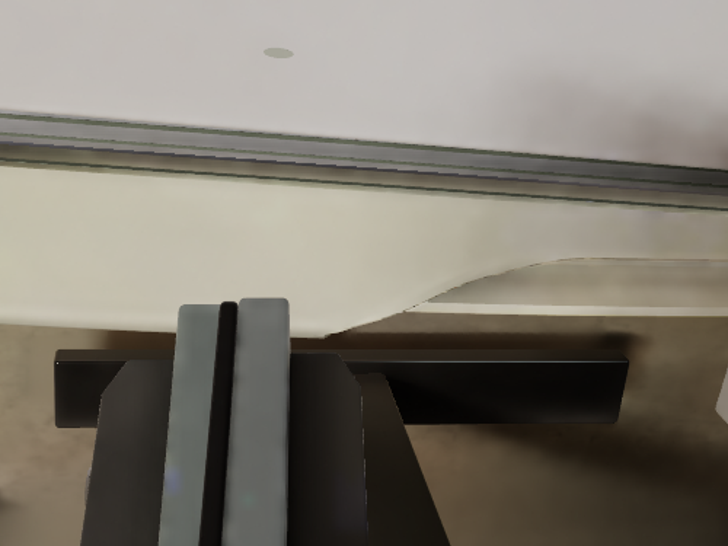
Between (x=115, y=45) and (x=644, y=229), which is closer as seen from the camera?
(x=115, y=45)

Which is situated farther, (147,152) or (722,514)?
(722,514)

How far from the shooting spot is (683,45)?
23.4cm

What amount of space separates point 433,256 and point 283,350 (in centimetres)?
14.9

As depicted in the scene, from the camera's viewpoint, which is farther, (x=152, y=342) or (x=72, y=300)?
(x=152, y=342)

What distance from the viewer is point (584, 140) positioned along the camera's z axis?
239mm

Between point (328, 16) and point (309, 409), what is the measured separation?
0.440ft

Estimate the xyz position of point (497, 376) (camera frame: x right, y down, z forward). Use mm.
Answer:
(139, 108, 1145)

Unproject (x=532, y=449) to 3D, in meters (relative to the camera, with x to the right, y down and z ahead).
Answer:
(0.200, 0.210, 1.310)

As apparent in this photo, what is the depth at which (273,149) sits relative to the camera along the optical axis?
0.24 metres

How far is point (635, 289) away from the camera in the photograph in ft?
0.96

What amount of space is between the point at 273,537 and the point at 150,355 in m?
1.01

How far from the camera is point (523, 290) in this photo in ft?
0.94

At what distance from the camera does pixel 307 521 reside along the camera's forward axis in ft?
0.30

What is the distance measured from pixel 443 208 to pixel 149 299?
0.227 ft

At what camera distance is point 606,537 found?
1.39m

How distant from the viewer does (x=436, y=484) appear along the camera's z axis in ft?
4.29

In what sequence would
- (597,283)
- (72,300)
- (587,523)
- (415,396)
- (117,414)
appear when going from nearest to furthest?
(117,414)
(72,300)
(597,283)
(415,396)
(587,523)

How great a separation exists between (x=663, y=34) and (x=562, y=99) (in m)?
0.03

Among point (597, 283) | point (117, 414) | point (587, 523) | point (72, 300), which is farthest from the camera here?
point (587, 523)

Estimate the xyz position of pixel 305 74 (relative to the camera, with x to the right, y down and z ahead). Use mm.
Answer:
(-12, -41, 222)

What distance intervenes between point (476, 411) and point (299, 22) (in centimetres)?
97.2

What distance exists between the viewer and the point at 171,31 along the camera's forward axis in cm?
21.3
